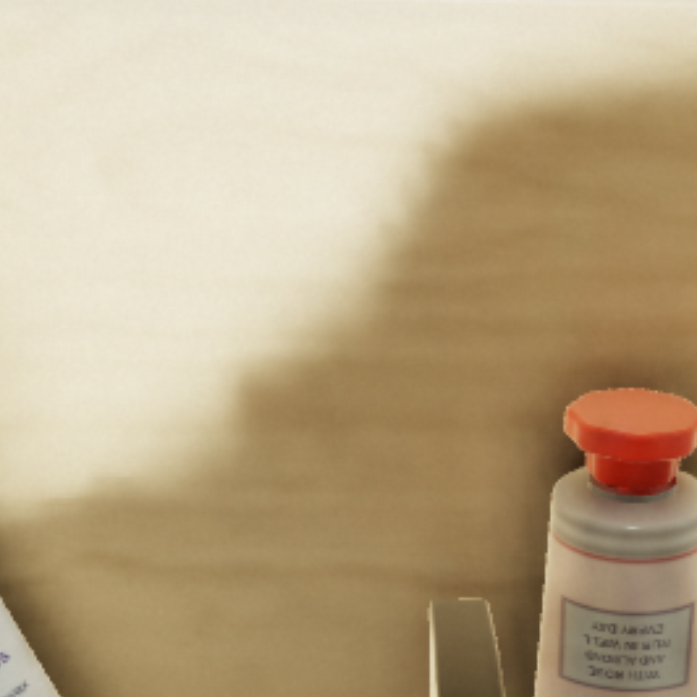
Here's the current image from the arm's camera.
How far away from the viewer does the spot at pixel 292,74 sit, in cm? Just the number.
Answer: 16.6
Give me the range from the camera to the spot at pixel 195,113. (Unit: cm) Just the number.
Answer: 16.7
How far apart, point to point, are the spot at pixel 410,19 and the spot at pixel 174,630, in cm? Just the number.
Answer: 8.8
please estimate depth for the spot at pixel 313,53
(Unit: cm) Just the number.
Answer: 16.5
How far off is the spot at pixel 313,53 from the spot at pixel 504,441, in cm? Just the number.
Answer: 5.5
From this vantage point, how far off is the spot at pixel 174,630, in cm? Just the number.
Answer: 18.3
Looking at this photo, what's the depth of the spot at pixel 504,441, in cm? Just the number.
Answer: 17.5
